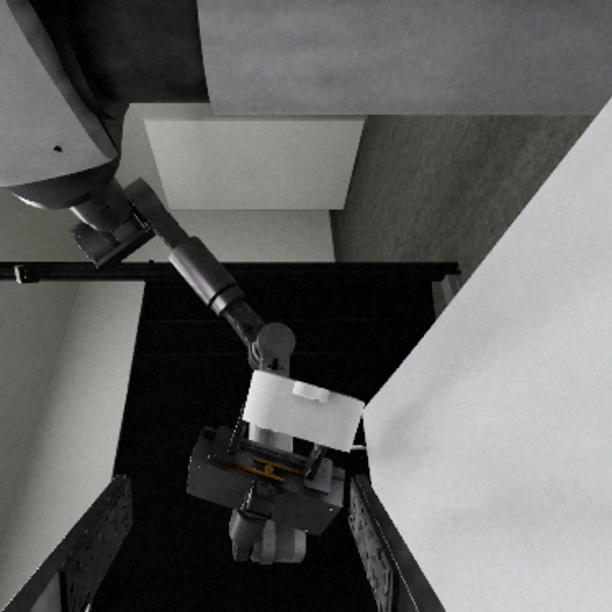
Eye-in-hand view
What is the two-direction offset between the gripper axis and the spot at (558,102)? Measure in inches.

11.3 inches right, 10.2 inches up

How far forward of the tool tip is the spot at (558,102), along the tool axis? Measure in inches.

about 9.0 inches

